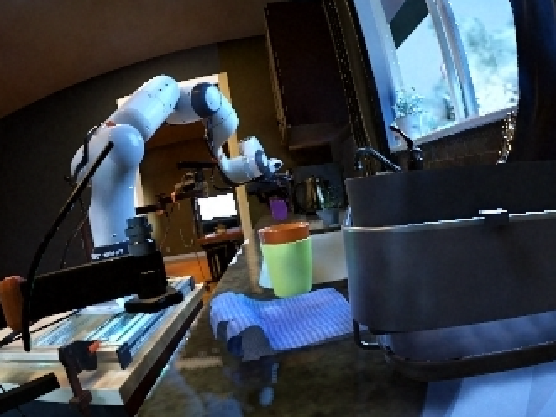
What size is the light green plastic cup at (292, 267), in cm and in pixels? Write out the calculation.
Real span ≈ 6.3 cm
Opposite edges: (269, 271), (312, 264)
Apparent span = √((312 − 269)² + (271 − 264)²) = 44 px
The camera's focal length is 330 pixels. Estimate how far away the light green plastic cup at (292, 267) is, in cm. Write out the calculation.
Depth = focal length × real span / apparent span = 330 × 6.3 / 44 = 47.2 cm
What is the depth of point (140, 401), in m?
0.505
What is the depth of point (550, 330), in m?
0.217
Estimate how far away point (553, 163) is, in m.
0.149
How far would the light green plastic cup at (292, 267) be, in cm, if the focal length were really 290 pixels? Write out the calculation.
Depth = focal length × real span / apparent span = 290 × 6.3 / 44 = 41.5 cm
